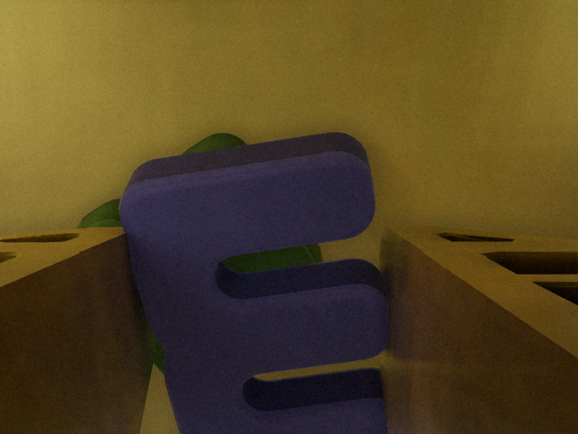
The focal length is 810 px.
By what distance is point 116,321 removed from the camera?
0.232 feet

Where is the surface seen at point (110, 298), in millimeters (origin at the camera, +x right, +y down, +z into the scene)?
(-15, 7, 69)

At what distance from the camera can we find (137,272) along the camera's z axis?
75 millimetres

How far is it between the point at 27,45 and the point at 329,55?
3.0cm

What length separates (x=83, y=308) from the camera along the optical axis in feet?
0.20

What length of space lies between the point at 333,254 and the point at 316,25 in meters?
0.03

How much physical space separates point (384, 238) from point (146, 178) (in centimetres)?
2.4

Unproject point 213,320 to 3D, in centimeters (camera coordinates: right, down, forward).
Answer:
(-0.7, 1.0, 7.7)

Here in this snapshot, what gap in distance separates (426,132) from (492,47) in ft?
0.04

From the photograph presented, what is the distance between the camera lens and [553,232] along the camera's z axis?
88mm

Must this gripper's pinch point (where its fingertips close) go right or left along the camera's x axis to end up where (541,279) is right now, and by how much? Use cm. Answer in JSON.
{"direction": "right", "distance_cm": 1.7}

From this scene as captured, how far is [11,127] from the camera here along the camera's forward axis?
0.09 metres

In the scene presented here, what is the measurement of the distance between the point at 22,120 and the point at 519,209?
2.10 inches

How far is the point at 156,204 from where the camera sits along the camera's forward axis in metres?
0.07

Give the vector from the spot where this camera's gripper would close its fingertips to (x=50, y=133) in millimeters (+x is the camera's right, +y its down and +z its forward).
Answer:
(-22, -16, 1)

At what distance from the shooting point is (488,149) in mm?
84

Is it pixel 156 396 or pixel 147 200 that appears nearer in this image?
pixel 147 200

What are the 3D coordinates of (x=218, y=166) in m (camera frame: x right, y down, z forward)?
(-0.006, -0.004, 0.072)

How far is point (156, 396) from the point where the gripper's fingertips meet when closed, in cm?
2.6

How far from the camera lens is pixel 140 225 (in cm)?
7.3

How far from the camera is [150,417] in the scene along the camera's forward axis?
0.10m

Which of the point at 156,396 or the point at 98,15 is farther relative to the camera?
the point at 156,396
